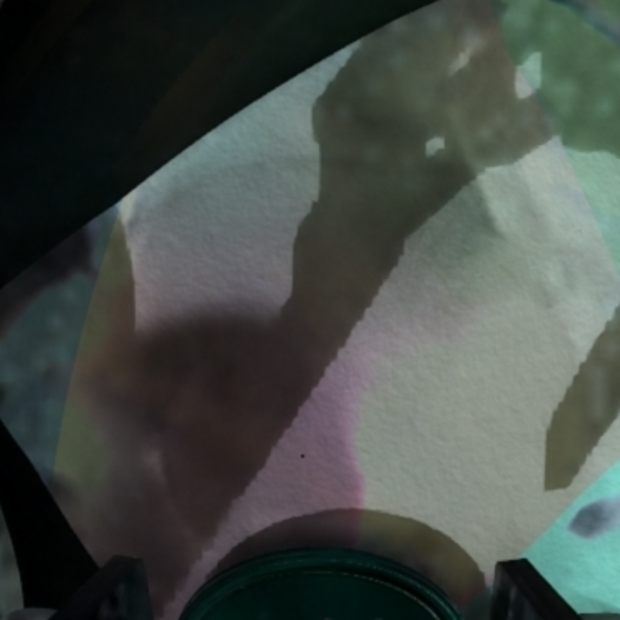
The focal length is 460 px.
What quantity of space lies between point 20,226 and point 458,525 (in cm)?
15.4

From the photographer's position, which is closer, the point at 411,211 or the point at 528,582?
the point at 528,582

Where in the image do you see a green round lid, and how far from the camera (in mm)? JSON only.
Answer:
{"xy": [338, 617], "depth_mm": 101}

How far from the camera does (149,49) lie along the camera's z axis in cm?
12.3

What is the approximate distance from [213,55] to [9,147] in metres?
0.075

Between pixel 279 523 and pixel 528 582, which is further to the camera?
pixel 279 523

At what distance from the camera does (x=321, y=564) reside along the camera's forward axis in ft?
0.338

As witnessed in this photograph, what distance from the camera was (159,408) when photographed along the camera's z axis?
11.3 cm

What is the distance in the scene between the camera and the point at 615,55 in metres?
0.103

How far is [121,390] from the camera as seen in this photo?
0.114 metres

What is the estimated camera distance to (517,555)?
0.346 feet

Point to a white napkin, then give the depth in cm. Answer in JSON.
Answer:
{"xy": [500, 333], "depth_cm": 11.0}

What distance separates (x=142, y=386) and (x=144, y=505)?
0.033 meters

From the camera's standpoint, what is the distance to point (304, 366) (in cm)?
11.2

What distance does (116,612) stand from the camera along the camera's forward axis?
7.4 centimetres

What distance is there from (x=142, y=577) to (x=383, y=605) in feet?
0.202

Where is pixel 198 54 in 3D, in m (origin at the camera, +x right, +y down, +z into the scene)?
(-0.035, -0.078, 0.122)

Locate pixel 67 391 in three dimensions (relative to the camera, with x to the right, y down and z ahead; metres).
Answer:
(-0.068, 0.023, 0.115)
